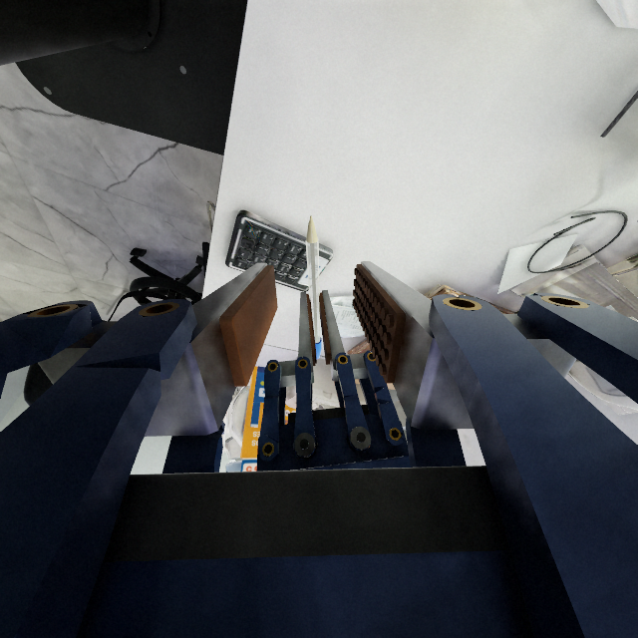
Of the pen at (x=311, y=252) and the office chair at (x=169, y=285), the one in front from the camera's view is the pen.
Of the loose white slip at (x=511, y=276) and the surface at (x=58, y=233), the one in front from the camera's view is the loose white slip at (x=511, y=276).
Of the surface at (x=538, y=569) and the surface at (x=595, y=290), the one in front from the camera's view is the surface at (x=538, y=569).
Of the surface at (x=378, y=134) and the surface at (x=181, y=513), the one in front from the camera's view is the surface at (x=181, y=513).
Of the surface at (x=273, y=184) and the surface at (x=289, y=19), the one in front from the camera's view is the surface at (x=289, y=19).
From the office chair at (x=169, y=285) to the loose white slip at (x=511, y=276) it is 1416 millimeters.
